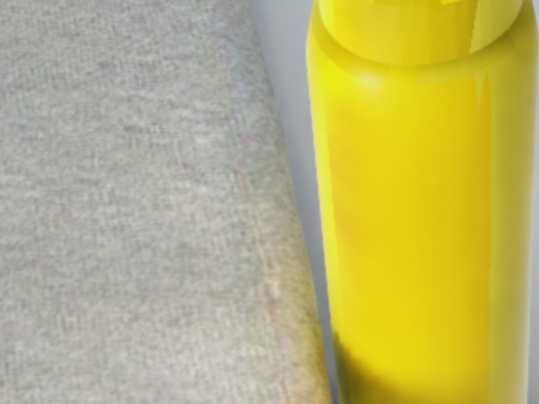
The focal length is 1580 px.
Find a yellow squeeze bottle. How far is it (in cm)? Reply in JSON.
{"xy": [393, 159], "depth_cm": 30.2}
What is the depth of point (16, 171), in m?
0.39
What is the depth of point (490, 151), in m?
0.31
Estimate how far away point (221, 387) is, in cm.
34.1
